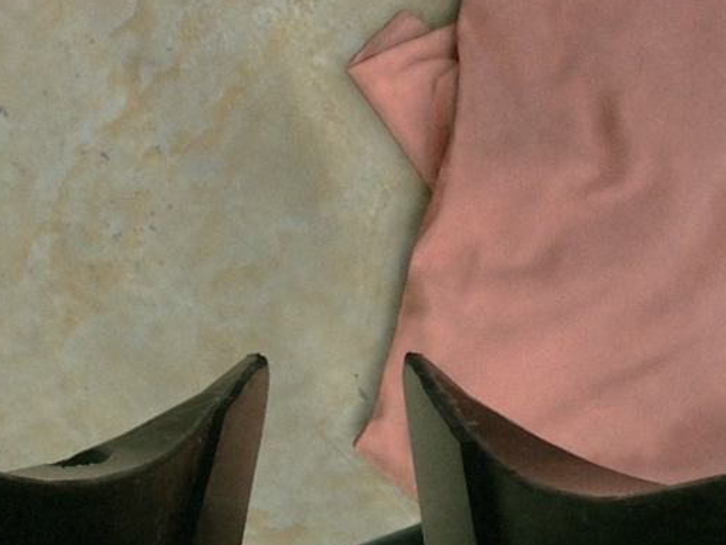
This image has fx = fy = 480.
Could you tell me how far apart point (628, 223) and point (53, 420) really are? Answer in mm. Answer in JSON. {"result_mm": 320}
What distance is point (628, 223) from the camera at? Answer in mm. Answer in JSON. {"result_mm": 208}
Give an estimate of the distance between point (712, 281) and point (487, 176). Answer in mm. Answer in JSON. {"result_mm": 102}
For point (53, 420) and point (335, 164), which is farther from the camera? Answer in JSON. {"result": "point (53, 420)"}
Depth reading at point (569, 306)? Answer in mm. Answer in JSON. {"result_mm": 215}
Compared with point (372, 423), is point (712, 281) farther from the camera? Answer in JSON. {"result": false}
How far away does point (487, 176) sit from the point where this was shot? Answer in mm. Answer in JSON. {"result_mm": 206}
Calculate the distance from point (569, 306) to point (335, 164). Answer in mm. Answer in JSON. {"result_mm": 124}
